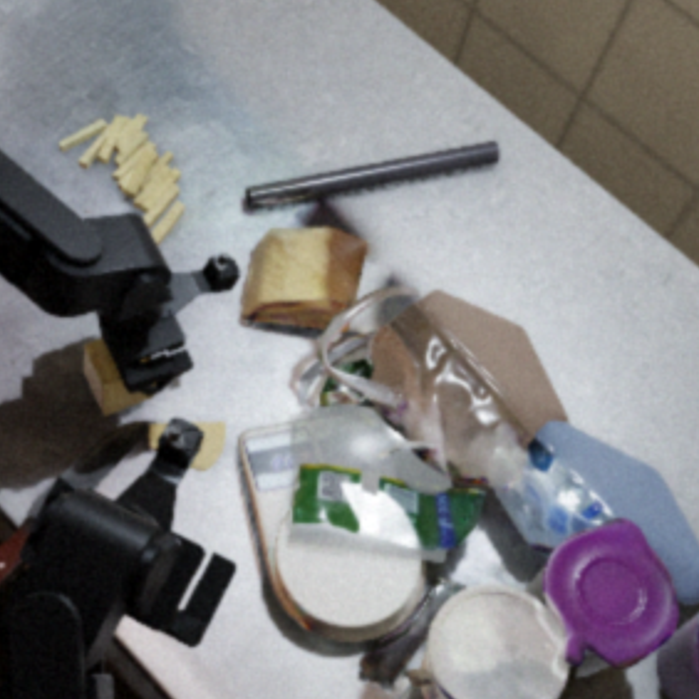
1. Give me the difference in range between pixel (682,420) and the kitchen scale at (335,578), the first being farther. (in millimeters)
182 mm.
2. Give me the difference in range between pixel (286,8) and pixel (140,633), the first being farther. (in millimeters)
395 mm.
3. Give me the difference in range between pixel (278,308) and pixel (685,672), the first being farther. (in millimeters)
159 mm.
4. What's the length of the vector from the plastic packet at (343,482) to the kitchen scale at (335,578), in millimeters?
96 mm.
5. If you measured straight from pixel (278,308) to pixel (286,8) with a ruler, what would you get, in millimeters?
450 mm.
